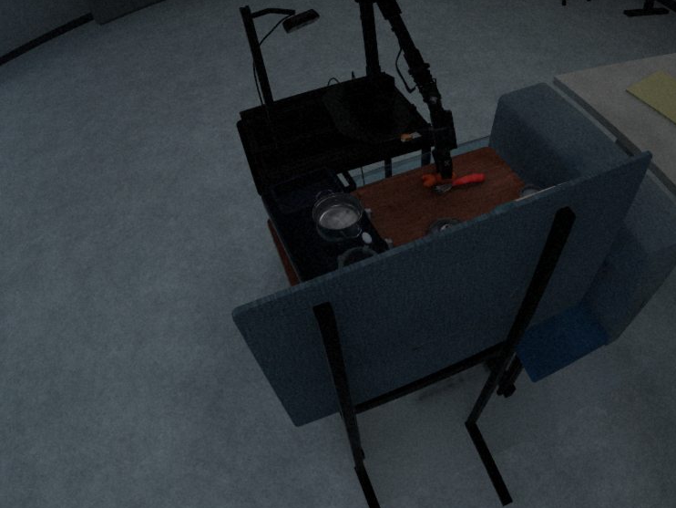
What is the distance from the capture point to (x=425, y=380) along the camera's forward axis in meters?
1.055

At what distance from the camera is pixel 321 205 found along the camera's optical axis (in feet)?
3.059

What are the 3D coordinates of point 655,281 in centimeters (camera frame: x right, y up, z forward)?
(69.6, -5.2, 85.0)

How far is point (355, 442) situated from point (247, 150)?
2.659 ft

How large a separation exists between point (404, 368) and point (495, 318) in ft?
0.612

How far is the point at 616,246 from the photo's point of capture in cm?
88.3

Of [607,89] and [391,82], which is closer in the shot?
[391,82]

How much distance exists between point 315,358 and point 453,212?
494mm

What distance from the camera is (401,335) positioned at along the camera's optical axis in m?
0.703

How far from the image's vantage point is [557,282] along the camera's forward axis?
0.801m

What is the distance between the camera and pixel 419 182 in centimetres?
104.7

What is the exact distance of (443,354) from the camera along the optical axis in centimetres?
83.2

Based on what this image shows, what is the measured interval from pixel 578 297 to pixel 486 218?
0.519m

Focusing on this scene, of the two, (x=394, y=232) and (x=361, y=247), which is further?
(x=394, y=232)

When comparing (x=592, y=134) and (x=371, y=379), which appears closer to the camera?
(x=371, y=379)

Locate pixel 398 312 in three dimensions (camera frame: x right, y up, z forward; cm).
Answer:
(8.6, -8.1, 64.5)

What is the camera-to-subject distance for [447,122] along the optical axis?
950 millimetres
